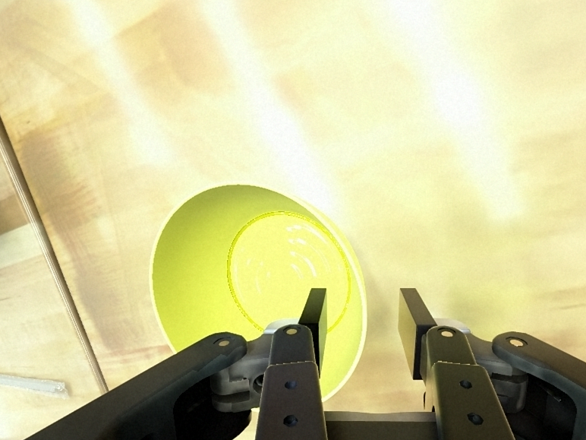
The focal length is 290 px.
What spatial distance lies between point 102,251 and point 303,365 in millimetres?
244

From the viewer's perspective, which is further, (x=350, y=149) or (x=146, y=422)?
(x=350, y=149)

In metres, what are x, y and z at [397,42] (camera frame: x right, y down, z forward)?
(0.056, -0.088, 0.144)

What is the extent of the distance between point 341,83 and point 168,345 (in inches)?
8.95

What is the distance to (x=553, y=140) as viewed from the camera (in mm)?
116

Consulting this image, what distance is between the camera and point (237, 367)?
0.272ft

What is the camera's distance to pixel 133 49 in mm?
220

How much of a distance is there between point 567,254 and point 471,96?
91 millimetres

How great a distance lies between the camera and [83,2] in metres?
0.232

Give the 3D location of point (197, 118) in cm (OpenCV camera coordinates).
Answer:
(-5.3, -6.2, 20.5)

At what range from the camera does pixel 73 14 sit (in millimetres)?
238

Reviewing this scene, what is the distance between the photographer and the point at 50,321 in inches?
12.09

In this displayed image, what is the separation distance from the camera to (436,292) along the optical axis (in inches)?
5.82

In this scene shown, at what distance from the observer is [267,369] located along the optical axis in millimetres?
65

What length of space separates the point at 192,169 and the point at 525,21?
0.652 feet

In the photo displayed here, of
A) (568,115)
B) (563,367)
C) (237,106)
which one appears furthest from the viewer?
(237,106)

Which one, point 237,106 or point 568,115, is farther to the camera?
point 237,106
